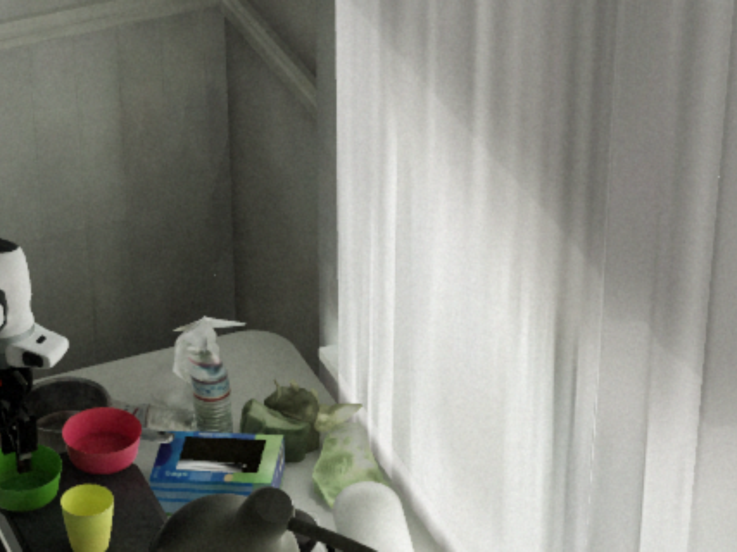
Work out how much farther the water bottle seen at (209, 413) lies from the camera than point (16, 373) does. [meters] Behind point (16, 373), at a greater camera distance, sits the water bottle seen at (209, 413), by 0.58 metres.
Can you tell how far the yellow cup seen at (95, 525) is from the camera in meters? From the lens, the yellow cup seen at (95, 525) is about 3.78 metres away.
Quick one: depth of point (320, 494) in meters? The picture puts point (320, 494) at a depth of 4.26 metres.
distance from camera to point (197, 506) in meters? Seen from the camera, point (197, 506) lies at a depth of 3.28 metres.
I need to know which is nearer the camera, point (25, 330) or point (87, 376). When point (25, 330) and point (87, 376) are compared by distance to the camera, the closer is point (25, 330).
Quick one: depth of the pink bowl seen at (99, 442) in meters? From the lens, the pink bowl seen at (99, 442) is about 4.05 metres away.
Is point (370, 535) out past 7 metres from the camera? (Y/N) N.
